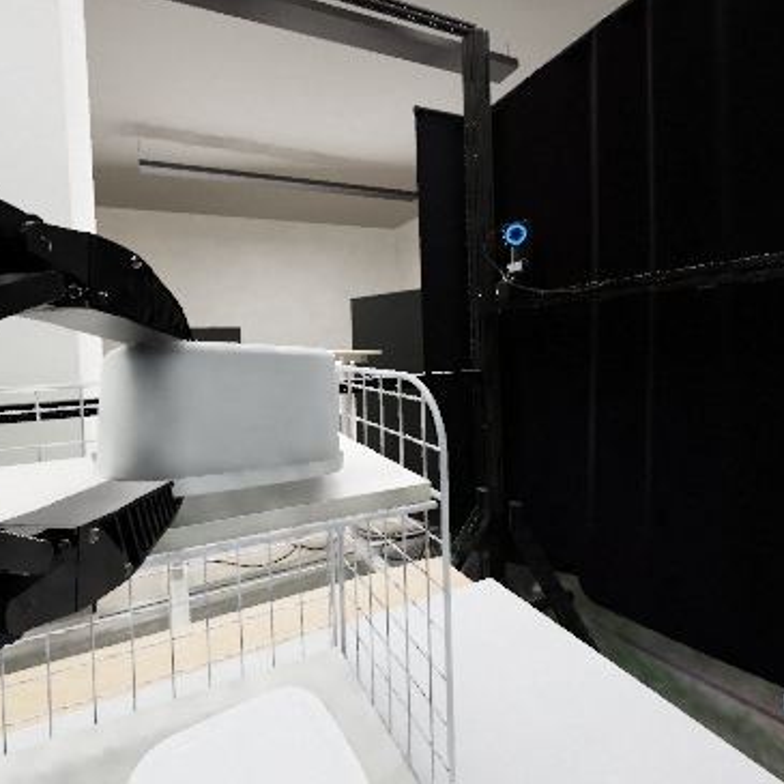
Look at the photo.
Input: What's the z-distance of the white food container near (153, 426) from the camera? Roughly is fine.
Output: 16 centimetres
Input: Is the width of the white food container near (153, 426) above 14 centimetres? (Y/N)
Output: N
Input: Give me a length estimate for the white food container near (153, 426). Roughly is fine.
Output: 11 centimetres
